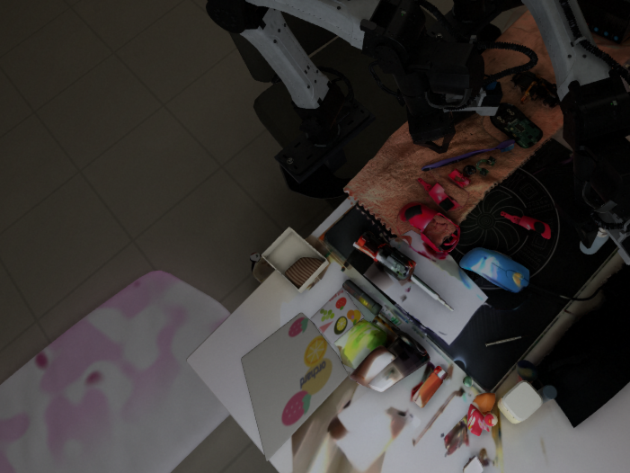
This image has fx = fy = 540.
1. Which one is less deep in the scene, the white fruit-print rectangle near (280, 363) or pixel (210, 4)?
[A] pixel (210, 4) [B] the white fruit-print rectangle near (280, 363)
[A] pixel (210, 4)
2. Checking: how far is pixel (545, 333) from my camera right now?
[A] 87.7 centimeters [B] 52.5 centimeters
[A] 87.7 centimeters
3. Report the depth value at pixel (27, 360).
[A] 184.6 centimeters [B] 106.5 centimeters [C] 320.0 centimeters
[A] 184.6 centimeters
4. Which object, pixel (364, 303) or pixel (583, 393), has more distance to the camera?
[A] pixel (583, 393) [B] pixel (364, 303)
[B] pixel (364, 303)
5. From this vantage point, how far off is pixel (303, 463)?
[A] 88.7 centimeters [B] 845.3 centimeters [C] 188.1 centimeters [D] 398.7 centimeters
[A] 88.7 centimeters
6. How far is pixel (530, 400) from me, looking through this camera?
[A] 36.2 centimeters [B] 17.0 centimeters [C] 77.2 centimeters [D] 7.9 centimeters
[C] 77.2 centimeters
